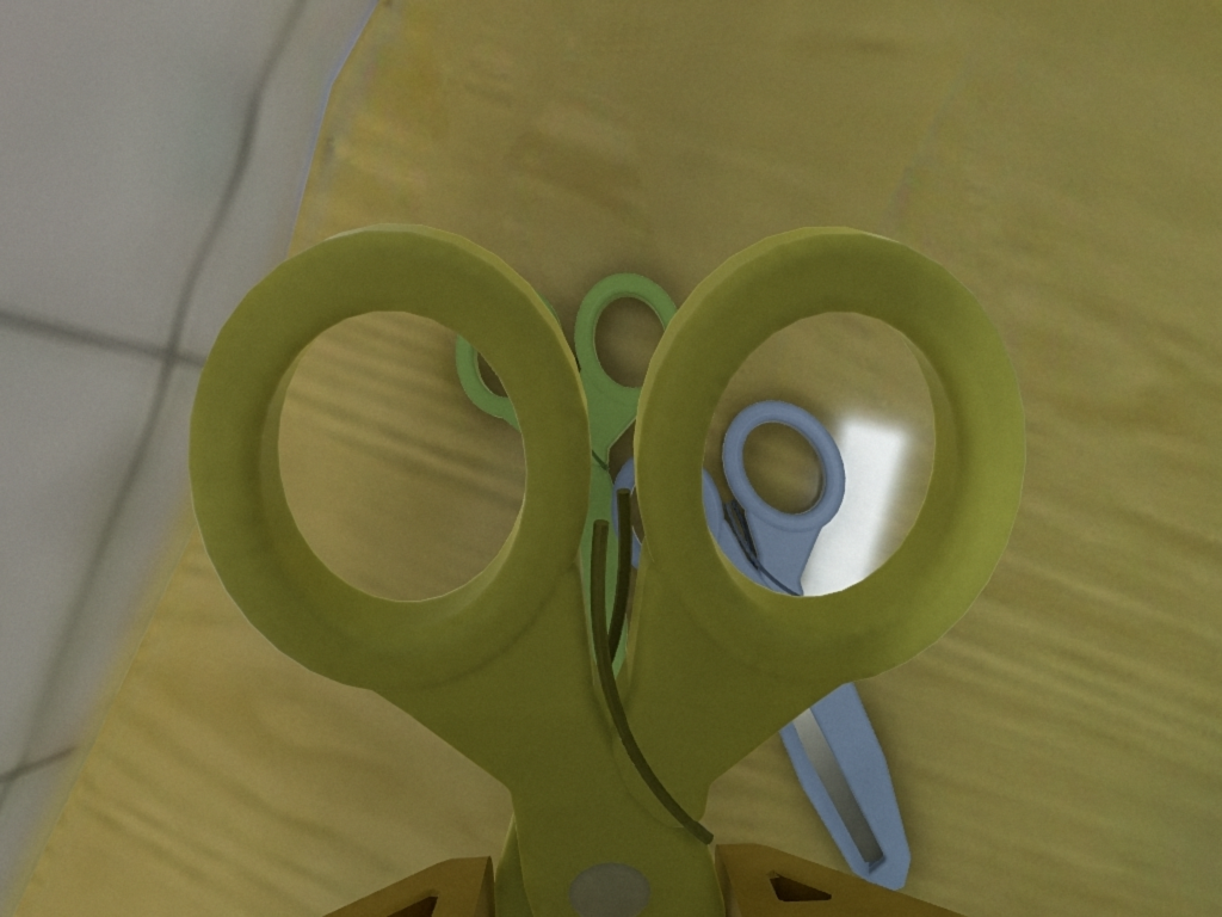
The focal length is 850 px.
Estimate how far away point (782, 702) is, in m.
0.072
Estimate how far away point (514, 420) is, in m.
0.231
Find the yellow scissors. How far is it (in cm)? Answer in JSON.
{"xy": [630, 744], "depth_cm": 7.2}
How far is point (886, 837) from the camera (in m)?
0.216
